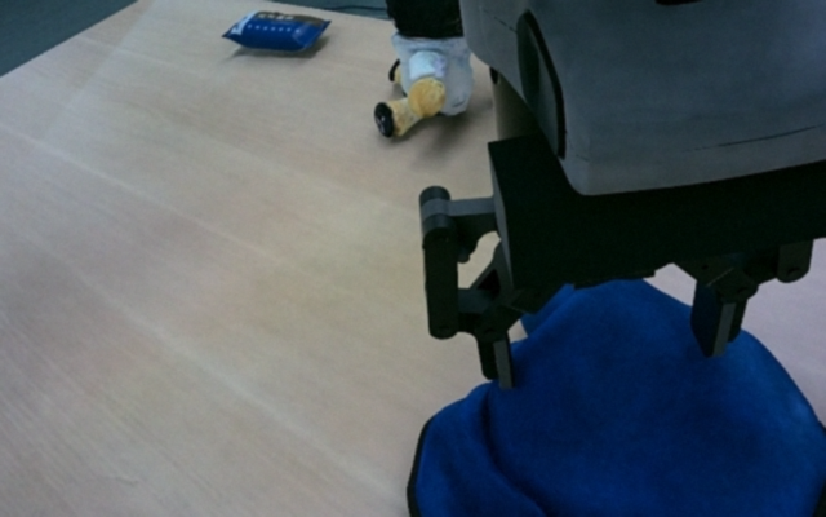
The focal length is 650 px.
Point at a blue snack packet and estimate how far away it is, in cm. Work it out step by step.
Position in the image: (265, 27)
Edges: (229, 29), (321, 34)
Size in pixels = √((321 - 229)² + (34 - 29)²) = 92 px
Physical size ≈ 11.2 cm
Depth = focal length × physical size / size in pixels = 650 × 11.2 / 92 = 79.1 cm
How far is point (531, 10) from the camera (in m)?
0.134
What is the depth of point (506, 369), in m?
0.281
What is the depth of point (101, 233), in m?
0.568
